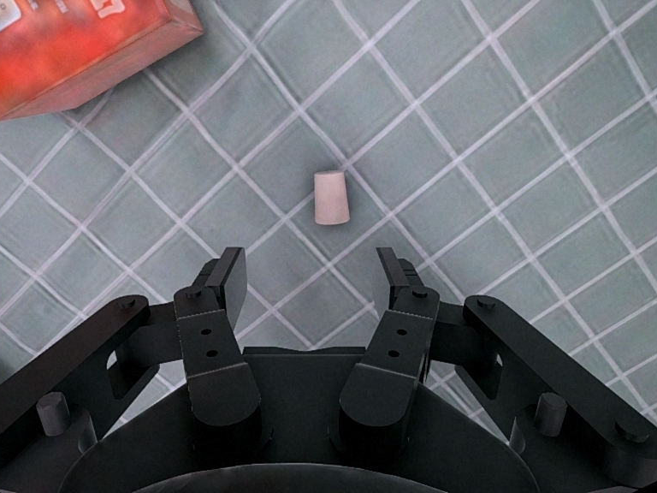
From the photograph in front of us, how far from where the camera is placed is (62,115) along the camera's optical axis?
0.702 feet

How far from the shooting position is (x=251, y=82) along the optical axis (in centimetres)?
21.1

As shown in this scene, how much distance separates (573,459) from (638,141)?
0.700ft

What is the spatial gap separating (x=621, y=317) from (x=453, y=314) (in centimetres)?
20.6

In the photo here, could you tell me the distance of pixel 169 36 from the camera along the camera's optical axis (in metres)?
0.171

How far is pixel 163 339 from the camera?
4.71 inches

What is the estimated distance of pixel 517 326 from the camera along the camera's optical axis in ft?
0.361

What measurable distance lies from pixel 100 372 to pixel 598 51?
25.8cm

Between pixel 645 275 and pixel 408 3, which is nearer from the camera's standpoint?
pixel 408 3

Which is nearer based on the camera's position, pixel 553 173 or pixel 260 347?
pixel 260 347

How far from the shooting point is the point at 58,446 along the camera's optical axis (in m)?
0.080

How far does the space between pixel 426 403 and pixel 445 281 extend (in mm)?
177

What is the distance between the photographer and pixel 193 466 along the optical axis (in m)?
0.069

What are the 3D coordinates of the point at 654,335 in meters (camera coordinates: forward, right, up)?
(0.271, 0.211, -0.058)

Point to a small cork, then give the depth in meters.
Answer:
[330,187], 0.214 meters

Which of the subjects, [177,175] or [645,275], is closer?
[177,175]

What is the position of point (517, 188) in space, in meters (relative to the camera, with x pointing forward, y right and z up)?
(0.234, 0.107, 0.033)

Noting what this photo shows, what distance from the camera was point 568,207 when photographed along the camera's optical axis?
23.9cm
